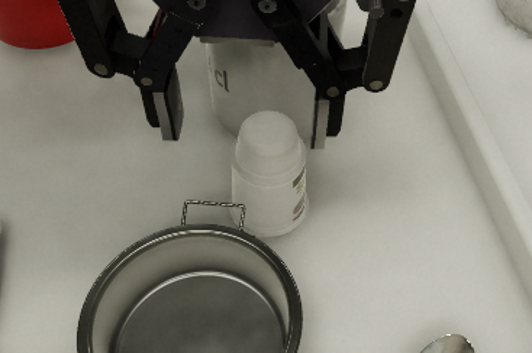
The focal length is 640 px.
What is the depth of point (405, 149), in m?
0.410
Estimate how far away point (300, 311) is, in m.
0.295
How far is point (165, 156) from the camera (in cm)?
39.3
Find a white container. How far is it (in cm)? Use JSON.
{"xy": [277, 191], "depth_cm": 33.2}
